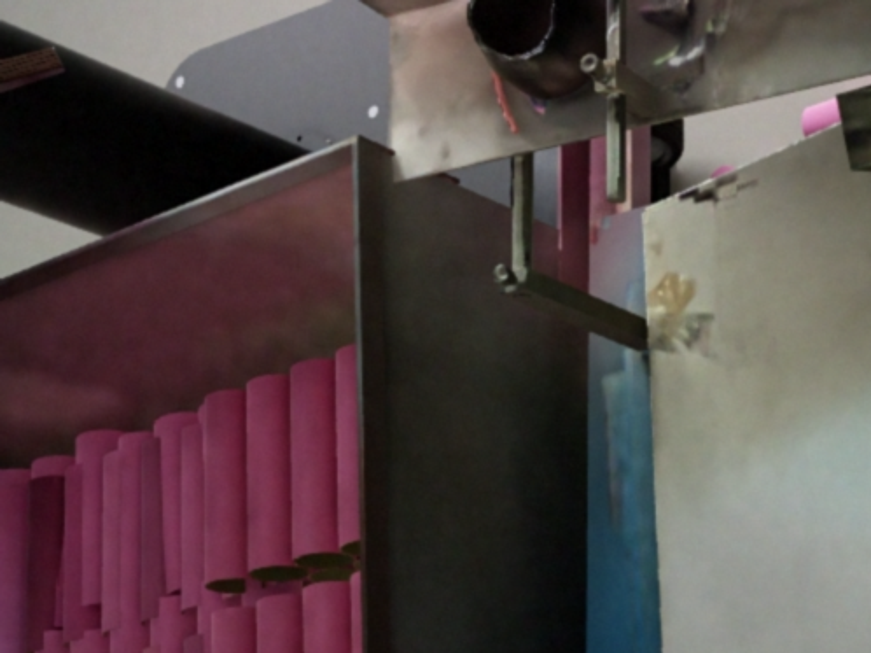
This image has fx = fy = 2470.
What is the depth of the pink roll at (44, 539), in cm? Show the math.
Real size ≈ 16.7 cm
Edges: (43, 649), (46, 476)
Apparent size = √((46 − 43)² + (649 − 476)²) = 173 px
Depth = focal length × real size ÷ apparent size = 2470 × 16.7 ÷ 173 = 238.4 cm
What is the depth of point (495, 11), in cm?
171.7
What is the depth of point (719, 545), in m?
1.714
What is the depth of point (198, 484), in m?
2.209
